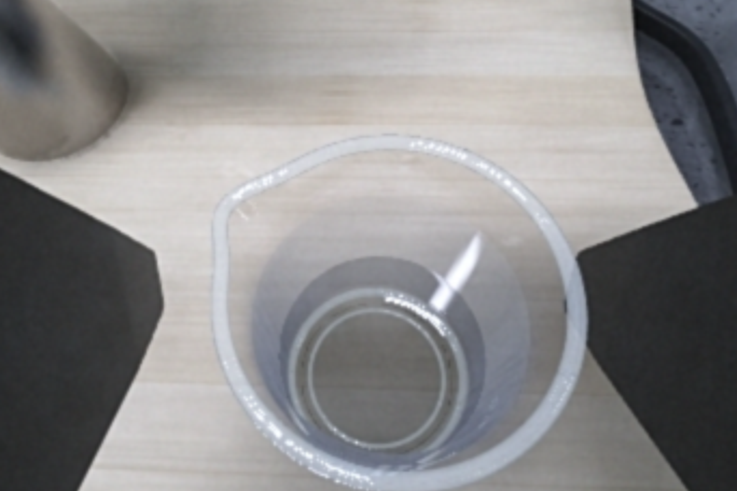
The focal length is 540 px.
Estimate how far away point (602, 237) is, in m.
0.14
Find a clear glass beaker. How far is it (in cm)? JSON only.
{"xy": [380, 300], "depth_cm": 10.8}
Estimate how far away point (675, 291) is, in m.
0.06
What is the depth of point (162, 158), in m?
0.15
